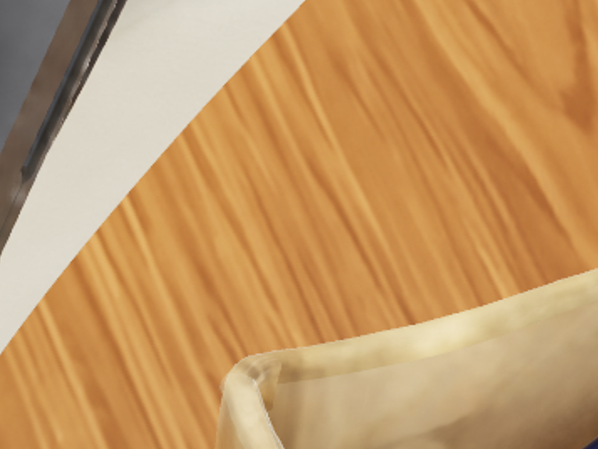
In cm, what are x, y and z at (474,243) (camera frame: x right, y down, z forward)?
(4.5, 0.5, 90.0)

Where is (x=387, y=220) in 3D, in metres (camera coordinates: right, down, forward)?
(0.023, -0.001, 0.902)

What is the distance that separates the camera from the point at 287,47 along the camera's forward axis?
3.093 feet

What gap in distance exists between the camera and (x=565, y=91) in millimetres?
945

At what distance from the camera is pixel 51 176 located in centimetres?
136.4

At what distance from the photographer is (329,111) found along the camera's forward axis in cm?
92.7

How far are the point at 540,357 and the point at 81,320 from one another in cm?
14.9

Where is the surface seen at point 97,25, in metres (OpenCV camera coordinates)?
(-0.028, -0.028, 0.484)

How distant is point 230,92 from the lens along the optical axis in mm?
927

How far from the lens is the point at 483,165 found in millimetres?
921

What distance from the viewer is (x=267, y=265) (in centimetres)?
88.5

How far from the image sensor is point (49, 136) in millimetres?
486

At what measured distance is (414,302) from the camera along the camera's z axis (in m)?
0.883
